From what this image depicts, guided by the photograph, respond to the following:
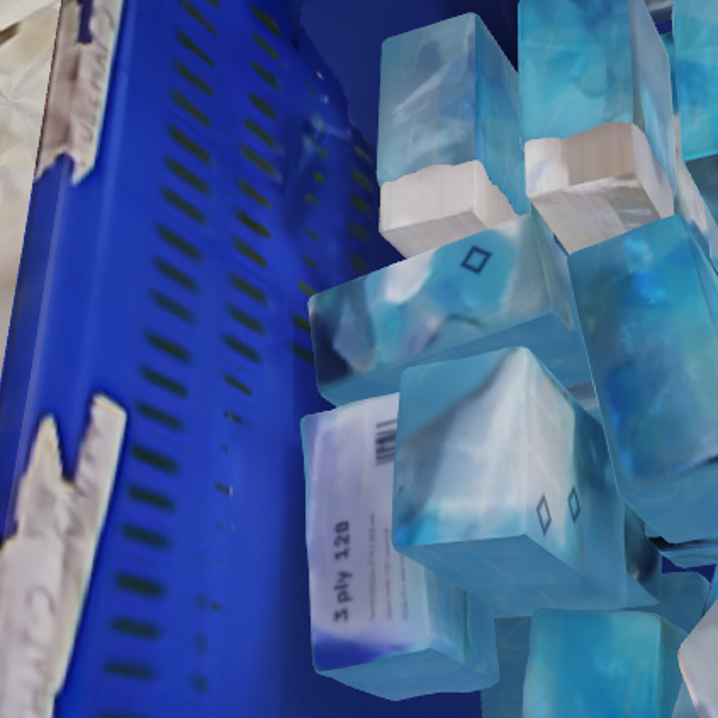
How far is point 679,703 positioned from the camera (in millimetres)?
519

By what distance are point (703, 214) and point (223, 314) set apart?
0.982 feet

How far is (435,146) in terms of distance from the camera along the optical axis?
696 millimetres

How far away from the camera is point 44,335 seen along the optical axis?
517 mm

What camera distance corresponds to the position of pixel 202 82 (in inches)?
25.83

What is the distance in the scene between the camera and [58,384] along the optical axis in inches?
20.29

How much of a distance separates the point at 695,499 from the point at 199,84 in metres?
0.338

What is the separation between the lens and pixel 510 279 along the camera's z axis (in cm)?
61.5

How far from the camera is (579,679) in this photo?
1.844ft

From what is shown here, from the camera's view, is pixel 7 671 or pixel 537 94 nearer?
pixel 7 671

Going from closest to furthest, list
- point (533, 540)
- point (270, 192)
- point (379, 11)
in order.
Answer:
point (533, 540), point (270, 192), point (379, 11)

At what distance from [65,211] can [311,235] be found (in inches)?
8.06

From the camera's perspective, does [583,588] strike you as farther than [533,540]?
Yes

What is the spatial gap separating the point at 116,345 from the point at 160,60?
168 millimetres

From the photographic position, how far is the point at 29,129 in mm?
1209

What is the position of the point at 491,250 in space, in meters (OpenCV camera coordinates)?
(0.069, -0.056, 0.627)

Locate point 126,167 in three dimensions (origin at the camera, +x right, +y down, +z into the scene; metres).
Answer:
(-0.113, -0.094, 0.585)

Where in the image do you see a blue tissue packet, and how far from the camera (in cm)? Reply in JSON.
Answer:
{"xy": [572, 89], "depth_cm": 66.5}
